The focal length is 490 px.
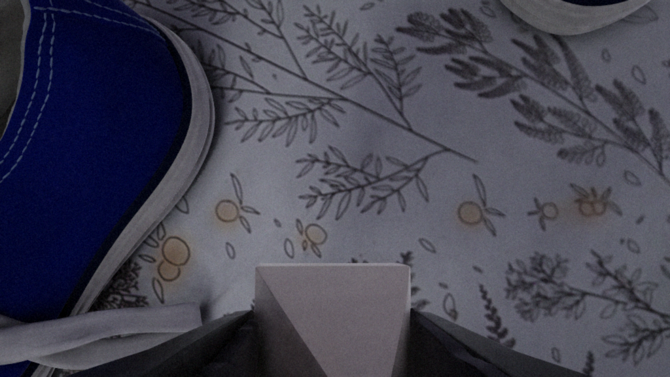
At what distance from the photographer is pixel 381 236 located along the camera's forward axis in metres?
0.178

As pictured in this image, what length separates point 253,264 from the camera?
0.593 feet

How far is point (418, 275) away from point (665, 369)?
0.090m

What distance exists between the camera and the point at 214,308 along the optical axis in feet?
0.593

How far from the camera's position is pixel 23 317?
0.482 feet

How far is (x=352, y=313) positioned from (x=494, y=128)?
0.120 metres

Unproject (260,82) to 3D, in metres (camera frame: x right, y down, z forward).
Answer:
(-0.028, -0.040, 0.184)

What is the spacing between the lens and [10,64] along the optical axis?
162 millimetres

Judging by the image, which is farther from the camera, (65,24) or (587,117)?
(587,117)

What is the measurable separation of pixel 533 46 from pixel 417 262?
0.089m

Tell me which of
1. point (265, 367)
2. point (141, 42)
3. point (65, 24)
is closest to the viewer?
point (265, 367)

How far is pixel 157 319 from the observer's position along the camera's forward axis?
156 millimetres

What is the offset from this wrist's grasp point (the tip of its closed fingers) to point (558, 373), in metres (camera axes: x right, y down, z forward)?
(0.024, -0.003, -0.045)

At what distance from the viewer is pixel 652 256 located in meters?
0.172

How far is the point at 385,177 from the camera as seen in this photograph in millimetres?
179

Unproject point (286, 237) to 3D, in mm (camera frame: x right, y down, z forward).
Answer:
(-18, 18, 180)

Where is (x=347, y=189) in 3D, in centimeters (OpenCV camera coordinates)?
(0.5, 0.0, 18.0)

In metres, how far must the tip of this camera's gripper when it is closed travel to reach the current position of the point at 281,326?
0.020

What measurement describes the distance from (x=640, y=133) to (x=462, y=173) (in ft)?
0.209

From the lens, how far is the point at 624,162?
0.174 m

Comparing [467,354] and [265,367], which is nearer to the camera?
[467,354]

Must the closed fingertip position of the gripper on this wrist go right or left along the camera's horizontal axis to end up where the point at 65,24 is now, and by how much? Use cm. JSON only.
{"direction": "left", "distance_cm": 6.4}

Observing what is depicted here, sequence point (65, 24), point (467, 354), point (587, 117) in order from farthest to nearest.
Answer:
point (587, 117), point (65, 24), point (467, 354)

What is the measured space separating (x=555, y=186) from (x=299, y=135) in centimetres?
9.4

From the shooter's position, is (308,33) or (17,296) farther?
(308,33)

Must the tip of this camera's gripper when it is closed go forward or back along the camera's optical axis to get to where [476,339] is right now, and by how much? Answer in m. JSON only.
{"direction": "back", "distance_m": 0.027}

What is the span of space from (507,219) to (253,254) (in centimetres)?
9.3
